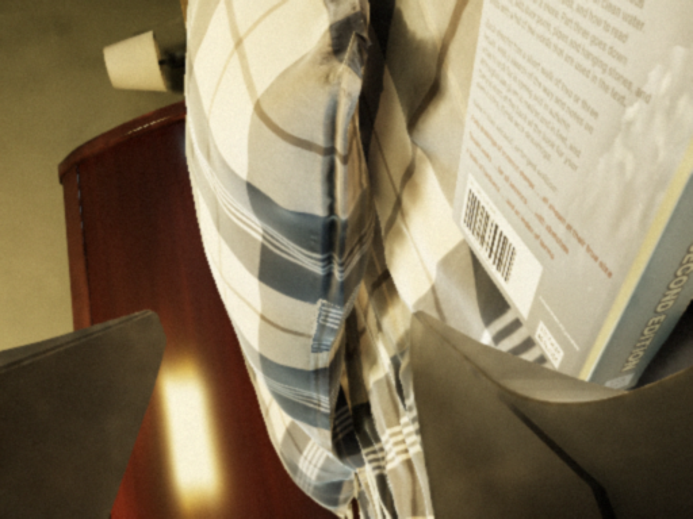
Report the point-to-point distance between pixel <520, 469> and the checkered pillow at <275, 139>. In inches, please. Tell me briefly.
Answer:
About 13.0 in.
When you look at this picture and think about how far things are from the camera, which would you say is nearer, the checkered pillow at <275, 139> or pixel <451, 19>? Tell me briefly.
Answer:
Should be pixel <451, 19>.
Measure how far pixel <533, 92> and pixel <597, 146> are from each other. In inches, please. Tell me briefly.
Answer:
My estimate is 1.3 in.
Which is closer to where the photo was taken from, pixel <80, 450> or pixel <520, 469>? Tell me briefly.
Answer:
Pixel <520, 469> is nearer.
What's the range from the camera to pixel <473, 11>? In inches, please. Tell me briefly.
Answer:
Close to 10.2 in.
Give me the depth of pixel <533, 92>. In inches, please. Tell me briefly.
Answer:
6.9 in.
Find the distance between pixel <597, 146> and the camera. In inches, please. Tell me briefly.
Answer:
It's about 6.0 in away.
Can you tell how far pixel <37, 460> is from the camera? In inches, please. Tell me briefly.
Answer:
Estimated at 3.3 in.
